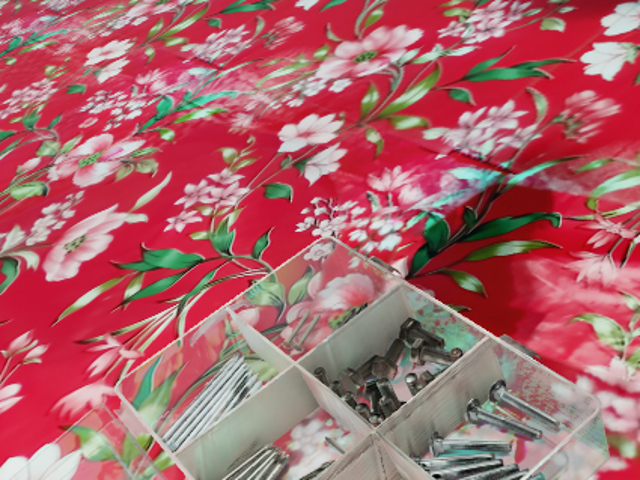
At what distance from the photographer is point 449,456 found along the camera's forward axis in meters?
0.468

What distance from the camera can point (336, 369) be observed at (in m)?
0.539

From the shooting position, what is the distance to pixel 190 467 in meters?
0.512

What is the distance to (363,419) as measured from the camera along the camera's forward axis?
1.549 feet
